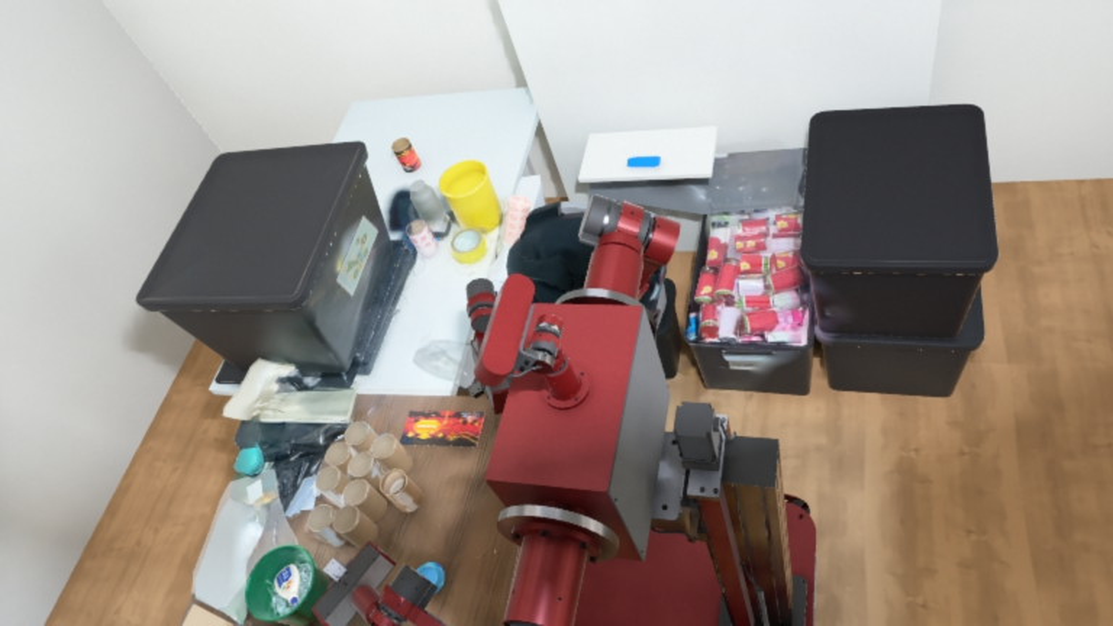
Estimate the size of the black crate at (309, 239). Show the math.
Real size: about 65.1 cm
Opposite edges: (226, 360), (350, 142)
Apparent size = sqrt((350 - 226)^2 + (360 - 142)^2) = 251 px
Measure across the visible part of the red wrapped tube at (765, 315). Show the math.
Real size: about 18.2 cm
Opposite edges: (740, 315), (804, 315)
Apparent size = 804 - 740 = 64 px
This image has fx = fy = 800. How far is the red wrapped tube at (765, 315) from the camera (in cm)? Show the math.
Depth = focal length * real size / apparent size = 800 * 18.2 / 64 = 227.5 cm
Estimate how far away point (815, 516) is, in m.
2.30
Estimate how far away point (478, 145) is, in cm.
257.5
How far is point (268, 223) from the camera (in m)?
1.95
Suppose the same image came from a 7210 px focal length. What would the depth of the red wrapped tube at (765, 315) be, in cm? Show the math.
Depth = focal length * real size / apparent size = 7210 * 18.2 / 64 = 2050.3 cm
